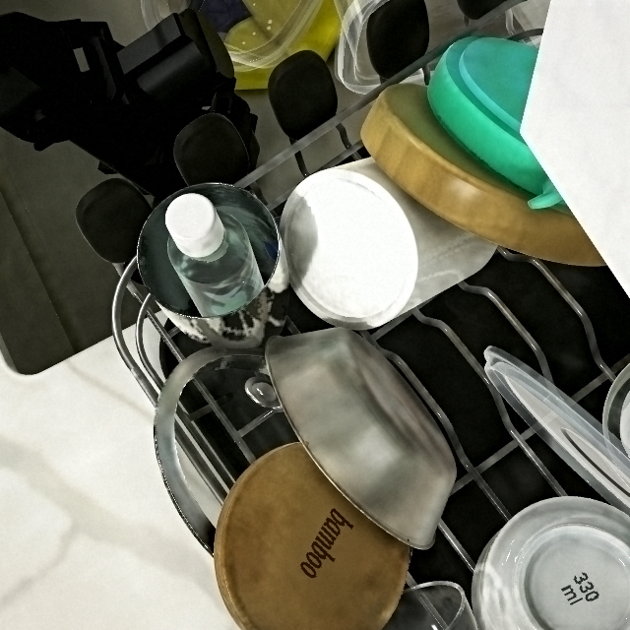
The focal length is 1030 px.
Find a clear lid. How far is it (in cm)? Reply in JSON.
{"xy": [567, 441], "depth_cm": 50.6}
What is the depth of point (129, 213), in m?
0.539
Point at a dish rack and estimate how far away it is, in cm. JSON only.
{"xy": [211, 146], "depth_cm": 53.8}
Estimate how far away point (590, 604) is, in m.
0.437
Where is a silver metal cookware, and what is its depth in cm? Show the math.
Location: (397, 446)
Opposite edges: (295, 334), (437, 524)
Span in the image = √((437 − 295)² + (524 − 334)²) = 237 px
True span ≈ 11.2 cm
Depth = focal length × true span ÷ span in the image = 1030 × 11.2 ÷ 237 = 48.7 cm
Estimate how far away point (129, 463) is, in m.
0.624
